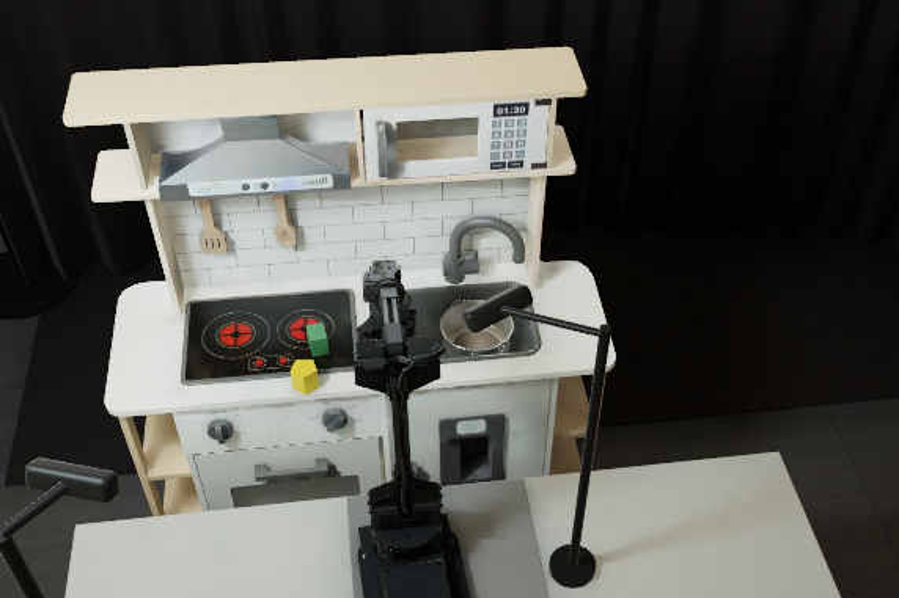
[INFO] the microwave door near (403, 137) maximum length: 0.9 feet.
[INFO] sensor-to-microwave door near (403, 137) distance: 5.1 feet.
